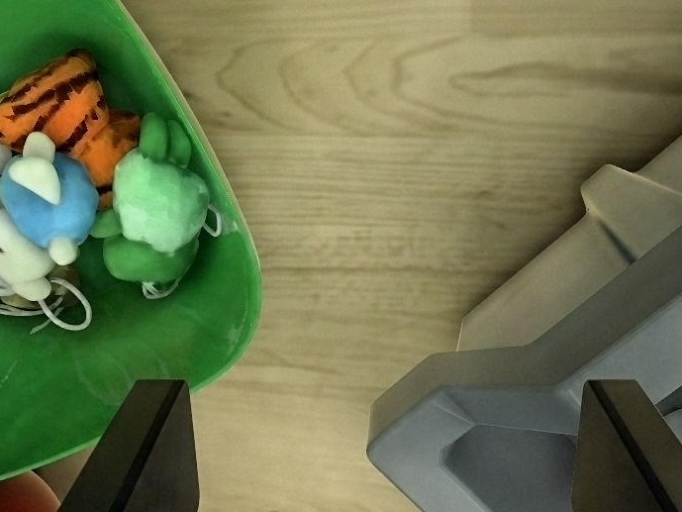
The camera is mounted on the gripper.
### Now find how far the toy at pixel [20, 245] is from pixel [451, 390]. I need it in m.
Close to 0.195 metres.

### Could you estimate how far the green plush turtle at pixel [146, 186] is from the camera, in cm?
About 29.0 centimetres from the camera.

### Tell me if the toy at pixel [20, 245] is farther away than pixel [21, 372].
no

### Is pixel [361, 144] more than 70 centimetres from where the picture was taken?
no

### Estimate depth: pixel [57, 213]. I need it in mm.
283 millimetres from the camera.

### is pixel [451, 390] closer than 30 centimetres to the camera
yes

